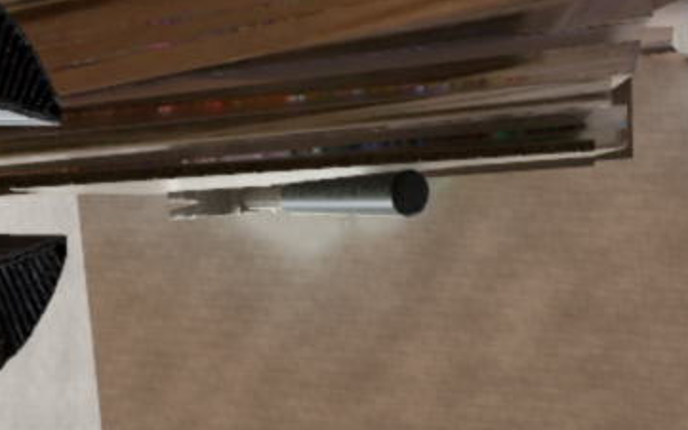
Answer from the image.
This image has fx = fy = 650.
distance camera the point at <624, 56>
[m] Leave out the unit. 0.414
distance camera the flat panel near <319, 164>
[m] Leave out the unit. 0.240
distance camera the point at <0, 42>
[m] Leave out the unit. 0.148
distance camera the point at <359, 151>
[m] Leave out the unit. 0.466
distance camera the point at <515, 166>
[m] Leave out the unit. 1.130
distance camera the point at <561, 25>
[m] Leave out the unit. 0.431
